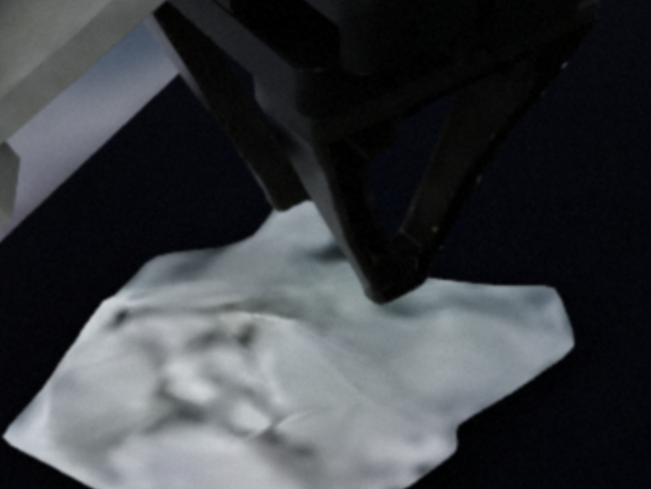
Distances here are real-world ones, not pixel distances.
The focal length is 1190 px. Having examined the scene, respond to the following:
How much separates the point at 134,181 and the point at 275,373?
0.111 m

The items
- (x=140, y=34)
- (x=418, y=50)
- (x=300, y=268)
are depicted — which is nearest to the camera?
(x=418, y=50)

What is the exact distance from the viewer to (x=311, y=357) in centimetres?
35.1

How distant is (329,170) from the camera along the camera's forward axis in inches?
7.76

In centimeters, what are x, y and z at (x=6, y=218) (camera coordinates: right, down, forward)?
(-4.9, -0.4, 18.8)

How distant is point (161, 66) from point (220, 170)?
76 mm

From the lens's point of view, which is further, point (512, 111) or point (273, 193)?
point (273, 193)

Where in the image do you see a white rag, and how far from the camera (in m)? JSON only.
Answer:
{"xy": [191, 414], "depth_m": 0.338}

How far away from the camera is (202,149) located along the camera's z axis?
1.433 ft

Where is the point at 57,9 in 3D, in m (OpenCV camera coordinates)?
(-0.038, -0.034, 0.175)

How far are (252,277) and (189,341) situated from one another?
0.113 ft

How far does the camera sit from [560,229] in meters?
0.398

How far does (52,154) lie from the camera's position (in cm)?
44.6

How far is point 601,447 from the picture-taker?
1.093 ft

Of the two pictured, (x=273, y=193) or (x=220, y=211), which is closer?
(x=273, y=193)

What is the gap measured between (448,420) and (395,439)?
0.017 meters

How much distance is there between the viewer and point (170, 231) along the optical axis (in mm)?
406

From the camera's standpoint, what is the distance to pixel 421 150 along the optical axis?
43.1 cm
